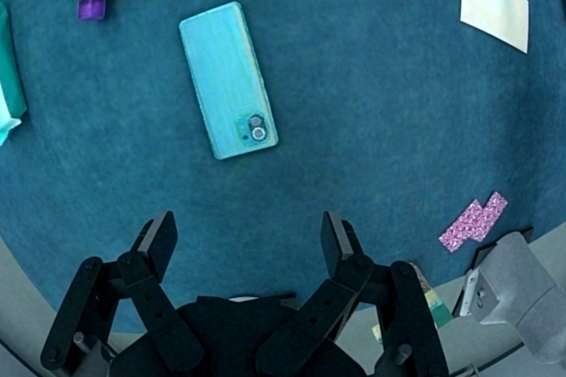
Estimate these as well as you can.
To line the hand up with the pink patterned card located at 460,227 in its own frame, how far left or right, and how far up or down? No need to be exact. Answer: Right by 31 cm / down by 13 cm
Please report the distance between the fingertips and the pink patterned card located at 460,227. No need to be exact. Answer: 37 cm
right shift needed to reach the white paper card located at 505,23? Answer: Yes
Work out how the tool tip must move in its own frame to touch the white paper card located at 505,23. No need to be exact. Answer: Right by 33 cm / up by 18 cm / forward by 15 cm
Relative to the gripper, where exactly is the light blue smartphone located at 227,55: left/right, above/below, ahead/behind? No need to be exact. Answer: Left by 3 cm / up by 9 cm / forward by 15 cm
